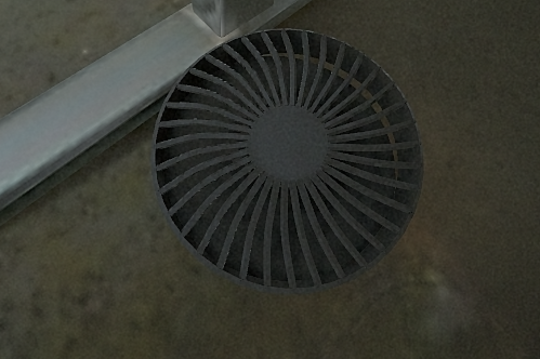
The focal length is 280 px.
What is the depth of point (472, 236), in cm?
28.8
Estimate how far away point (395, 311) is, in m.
0.26
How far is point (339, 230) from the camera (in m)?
0.19
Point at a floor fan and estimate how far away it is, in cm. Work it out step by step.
Location: (254, 131)
Endpoints: (164, 100), (410, 222)
Apparent span = sqrt((410 - 164)^2 + (222 - 100)^2) = 275 px
Actual span: about 20.3 cm
Distance = focal length * actual span / apparent span = 280 * 20.3 / 275 = 20.7 cm
